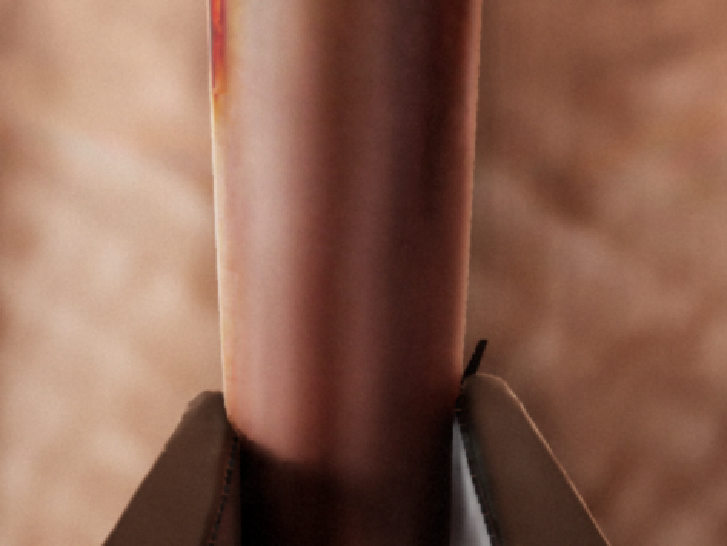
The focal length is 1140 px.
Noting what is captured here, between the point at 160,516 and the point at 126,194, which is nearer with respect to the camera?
the point at 160,516

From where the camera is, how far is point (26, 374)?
0.124m

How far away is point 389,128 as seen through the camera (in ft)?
0.271

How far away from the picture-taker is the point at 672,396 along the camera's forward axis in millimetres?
109

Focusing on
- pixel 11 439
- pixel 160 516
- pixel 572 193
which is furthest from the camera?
pixel 11 439

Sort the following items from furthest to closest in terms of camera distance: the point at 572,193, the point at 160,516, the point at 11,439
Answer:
1. the point at 11,439
2. the point at 572,193
3. the point at 160,516

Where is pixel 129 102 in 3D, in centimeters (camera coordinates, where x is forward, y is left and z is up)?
(11.3, 2.3, 1.7)

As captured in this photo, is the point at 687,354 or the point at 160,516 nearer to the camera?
the point at 160,516

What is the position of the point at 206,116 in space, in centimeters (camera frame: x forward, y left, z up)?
(11.1, 1.5, 1.5)

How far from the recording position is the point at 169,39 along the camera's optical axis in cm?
11.0

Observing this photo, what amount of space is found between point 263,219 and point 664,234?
1.58 inches

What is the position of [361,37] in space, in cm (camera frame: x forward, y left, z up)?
(8.0, 0.0, 1.7)

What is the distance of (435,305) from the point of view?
0.090 m

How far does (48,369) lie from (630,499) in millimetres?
62

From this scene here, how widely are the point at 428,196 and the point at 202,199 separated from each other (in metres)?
0.035

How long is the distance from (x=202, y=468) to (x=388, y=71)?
1.30 inches

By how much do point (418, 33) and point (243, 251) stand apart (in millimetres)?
21

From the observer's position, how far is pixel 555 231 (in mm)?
107

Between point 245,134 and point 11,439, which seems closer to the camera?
point 245,134

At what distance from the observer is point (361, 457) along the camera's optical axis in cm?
9.0

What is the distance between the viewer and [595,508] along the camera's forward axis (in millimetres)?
114

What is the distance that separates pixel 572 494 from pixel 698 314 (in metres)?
0.032

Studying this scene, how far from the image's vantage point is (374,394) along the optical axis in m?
0.089
